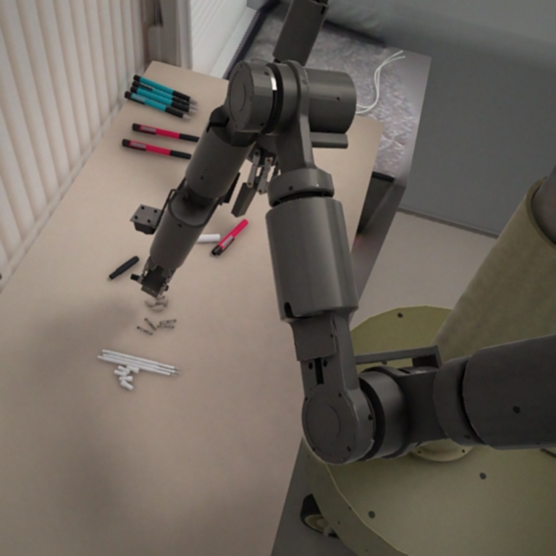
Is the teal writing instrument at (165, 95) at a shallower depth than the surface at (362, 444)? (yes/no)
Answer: no
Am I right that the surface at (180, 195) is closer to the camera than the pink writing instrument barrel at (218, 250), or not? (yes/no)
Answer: yes
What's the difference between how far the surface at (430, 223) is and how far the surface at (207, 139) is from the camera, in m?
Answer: The surface at (430, 223) is farther by 1.502 metres.
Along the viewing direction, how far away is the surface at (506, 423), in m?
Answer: Maybe 0.408 metres.
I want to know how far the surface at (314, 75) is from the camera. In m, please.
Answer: Its depth is about 0.532 metres.
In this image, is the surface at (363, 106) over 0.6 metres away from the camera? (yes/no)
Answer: yes
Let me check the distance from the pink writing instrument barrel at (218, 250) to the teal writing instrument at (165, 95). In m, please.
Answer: I'd say 0.364 metres.
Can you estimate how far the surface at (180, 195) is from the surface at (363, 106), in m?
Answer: 0.919 metres or so.
